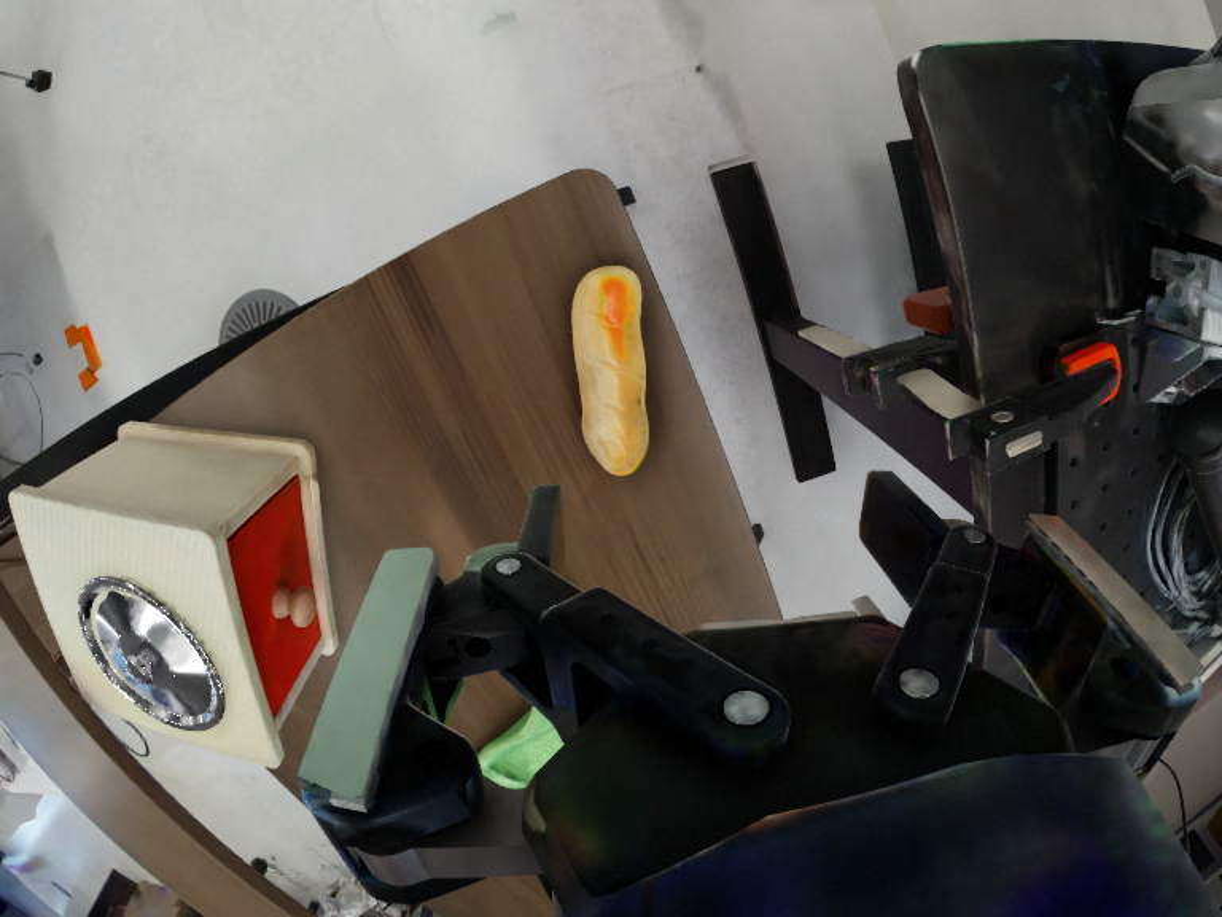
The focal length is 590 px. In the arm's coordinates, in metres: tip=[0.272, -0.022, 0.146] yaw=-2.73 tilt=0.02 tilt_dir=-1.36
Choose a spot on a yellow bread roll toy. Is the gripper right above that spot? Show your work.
Yellow bread roll toy: at (597, 319)
Where the gripper would land: (662, 382)
Offset right in the picture ≈ -0.031 m
Offset up in the picture ≈ 0.036 m
Picture right, in the arm's axes = (cos(yaw), sin(yaw)) = (cos(-2.73), sin(-2.73)) = (-0.916, -0.400)
Picture up, in the arm's axes = (-sin(yaw), cos(yaw)) = (0.400, -0.916)
Move = offset right × picture right + offset up × picture up = -0.031 × (-0.916, -0.400) + 0.036 × (0.400, -0.916) = (0.043, -0.021) m
New position = tip + move = (0.272, -0.022) + (0.043, -0.021) = (0.315, -0.043) m
Length of the move = √(0.043² + (-0.021)²) = 0.048 m
Lined up (within 0.02 m)? 0.048 ≥ 0.02, so no
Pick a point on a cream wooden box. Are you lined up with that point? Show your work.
Cream wooden box: at (225, 550)
Where the gripper would land: (662, 382)
Offset right in the picture ≈ -0.190 m
Offset up in the picture ≈ -0.034 m
Picture right, in the arm's axes = (cos(yaw), sin(yaw)) = (cos(-2.73), sin(-2.73)) = (-0.916, -0.400)
Picture up, in the arm's axes = (-sin(yaw), cos(yaw)) = (0.400, -0.916)
Move = offset right × picture right + offset up × picture up = -0.190 × (-0.916, -0.400) + (-0.034) × (0.400, -0.916) = (0.160, 0.107) m
New position = tip + move = (0.272, -0.022) + (0.160, 0.107) = (0.432, 0.085) m
Length of the move = √(0.160² + 0.107²) = 0.192 m
Lined up (within 0.02 m)? 0.192 ≥ 0.02, so no
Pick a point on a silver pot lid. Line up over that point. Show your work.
Silver pot lid: at (142, 655)
Where the gripper would land: (662, 382)
Offset right in the picture ≈ -0.264 m
Offset up in the picture ≈ -0.091 m
Picture right, in the arm's axes = (cos(yaw), sin(yaw)) = (cos(-2.73), sin(-2.73)) = (-0.916, -0.400)
Picture up, in the arm's axes = (-sin(yaw), cos(yaw)) = (0.400, -0.916)
Move = offset right × picture right + offset up × picture up = -0.264 × (-0.916, -0.400) + (-0.091) × (0.400, -0.916) = (0.205, 0.189) m
New position = tip + move = (0.272, -0.022) + (0.205, 0.189) = (0.477, 0.167) m
Length of the move = √(0.205² + 0.189²) = 0.279 m
Lined up before moving (within 0.02 m)? 0.279 ≥ 0.02, so no
